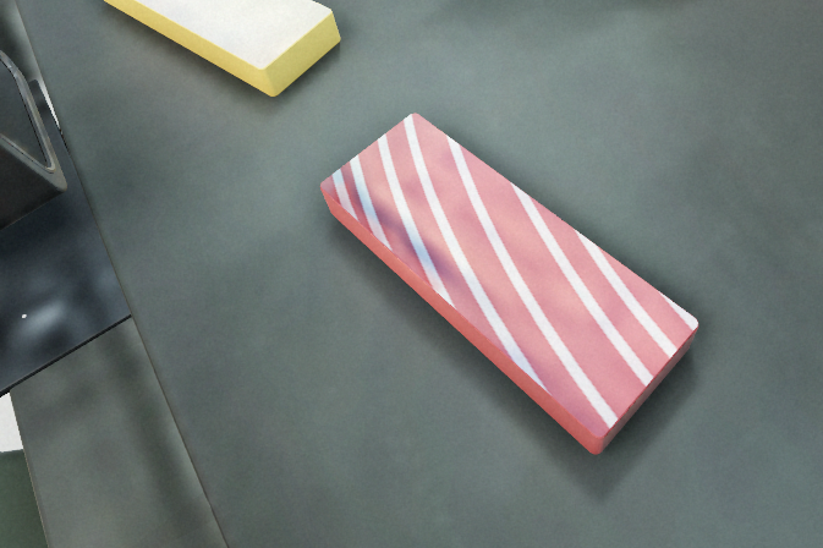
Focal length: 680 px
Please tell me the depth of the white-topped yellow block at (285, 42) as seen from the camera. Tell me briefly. 17.3 centimetres or so.
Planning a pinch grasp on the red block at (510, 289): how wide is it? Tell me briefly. I'd estimate 2.9 centimetres.
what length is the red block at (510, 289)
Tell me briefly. Roughly 7.6 centimetres.
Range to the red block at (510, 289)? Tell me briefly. Around 12.6 centimetres.
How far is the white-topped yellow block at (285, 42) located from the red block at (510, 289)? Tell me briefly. Just about 9.1 centimetres.
